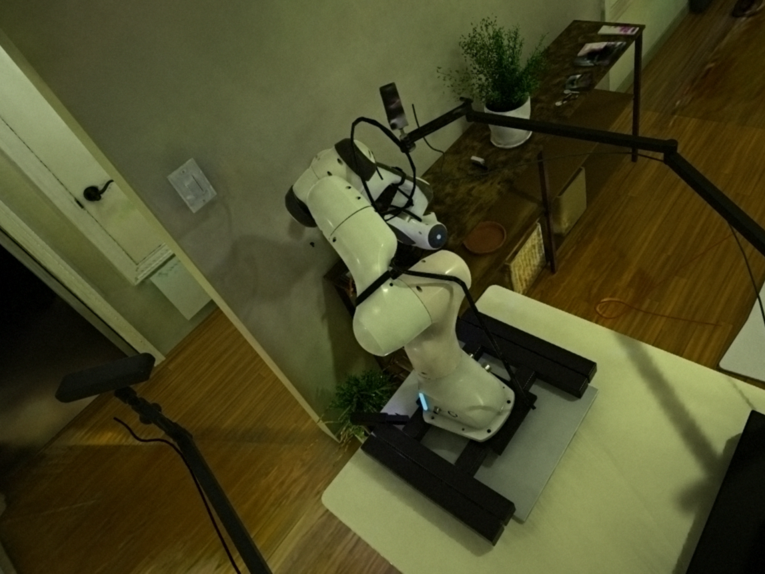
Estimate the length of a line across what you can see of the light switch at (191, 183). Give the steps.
True span: about 12.1 cm
Endpoints: (179, 167), (206, 203)
Apparent span = sqrt((206 - 179)^2 + (203 - 167)^2) = 45 px
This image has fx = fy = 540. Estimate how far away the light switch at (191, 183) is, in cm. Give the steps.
Depth = focal length * true span / apparent span = 540 * 12.1 / 45 = 145.2 cm
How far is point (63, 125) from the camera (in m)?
2.172
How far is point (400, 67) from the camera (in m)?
1.840
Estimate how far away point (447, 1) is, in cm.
191.6
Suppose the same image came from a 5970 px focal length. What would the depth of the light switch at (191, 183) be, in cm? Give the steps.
Depth = focal length * true span / apparent span = 5970 * 12.1 / 45 = 1605.3 cm
